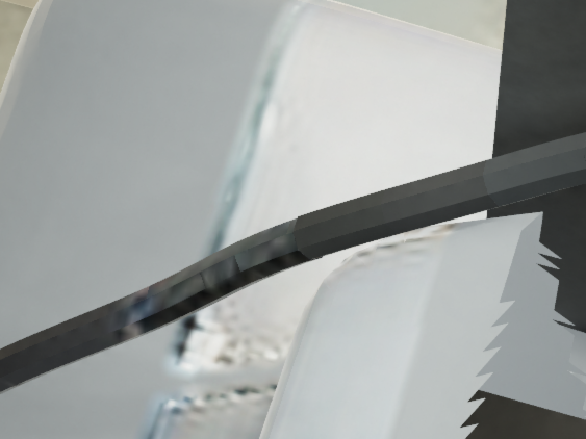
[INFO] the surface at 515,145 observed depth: 72.4 centimetres
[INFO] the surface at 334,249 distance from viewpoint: 69.5 centimetres
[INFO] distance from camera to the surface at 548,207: 75.7 centimetres
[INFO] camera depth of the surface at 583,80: 67.1 centimetres
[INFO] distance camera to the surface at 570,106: 68.8 centimetres
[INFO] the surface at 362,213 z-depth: 68.0 centimetres
